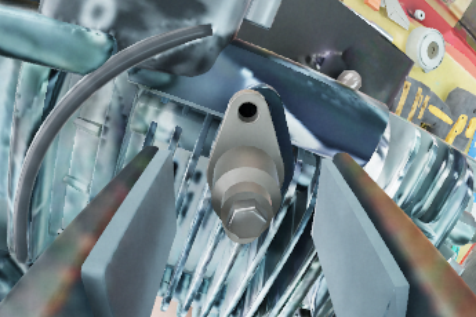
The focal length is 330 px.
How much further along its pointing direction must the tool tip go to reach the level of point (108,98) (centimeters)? That'd be 3.2 cm.
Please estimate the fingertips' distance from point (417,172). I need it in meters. About 0.068 m from point (417,172).
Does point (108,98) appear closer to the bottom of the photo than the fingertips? No.
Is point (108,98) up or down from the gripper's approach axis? Move up.
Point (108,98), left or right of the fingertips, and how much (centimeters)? From here, 4.4 cm to the left.
